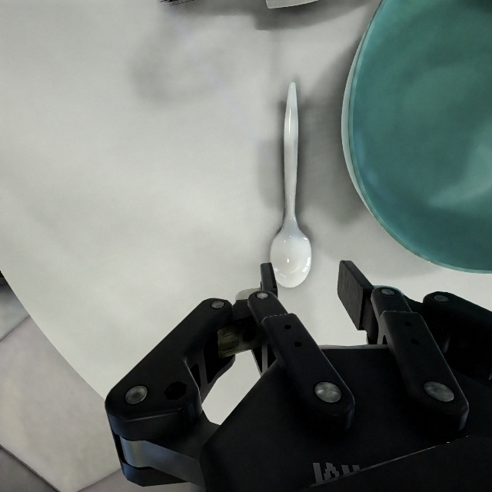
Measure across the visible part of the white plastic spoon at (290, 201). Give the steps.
True size ~ 14.0 cm
Edge pixels: (290, 82), (290, 287)
Size in pixels = 287 - 82 = 205 px
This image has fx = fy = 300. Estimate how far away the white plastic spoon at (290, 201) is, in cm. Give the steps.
Depth = focal length * true size / size in pixels = 300 * 14.0 / 205 = 20.5 cm
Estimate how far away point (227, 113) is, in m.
0.204
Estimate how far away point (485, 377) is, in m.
0.101
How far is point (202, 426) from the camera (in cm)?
7.7
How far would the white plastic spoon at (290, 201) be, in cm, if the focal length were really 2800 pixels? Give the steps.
Depth = focal length * true size / size in pixels = 2800 * 14.0 / 205 = 191.2 cm
